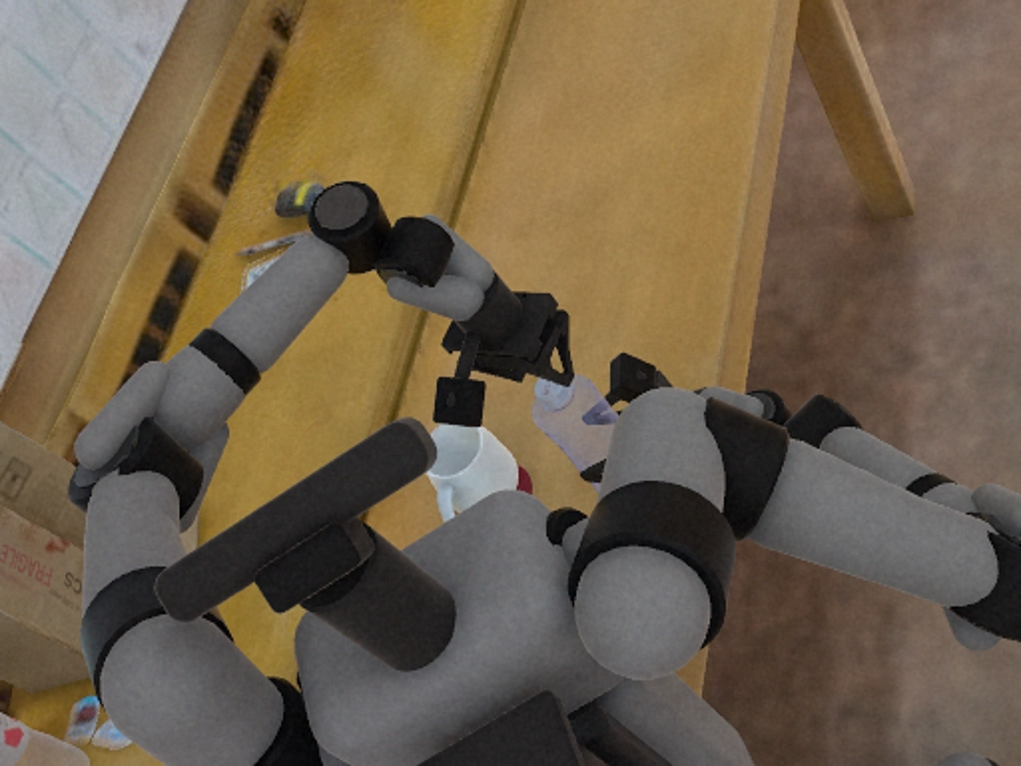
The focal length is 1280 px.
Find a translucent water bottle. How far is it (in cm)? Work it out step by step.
Pixel: (591, 433)
Edge pixels: (552, 442), (605, 400)
Size in pixels = √((605 − 552)² + (442 − 400)²) = 68 px
Physical size ≈ 6.7 cm
Depth = focal length × physical size / size in pixels = 1280 × 6.7 / 68 = 126.1 cm
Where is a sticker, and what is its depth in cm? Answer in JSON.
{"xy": [84, 725], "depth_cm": 157.6}
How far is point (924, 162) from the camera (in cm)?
246.1
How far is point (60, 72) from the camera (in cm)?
186.4
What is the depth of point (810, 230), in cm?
251.0
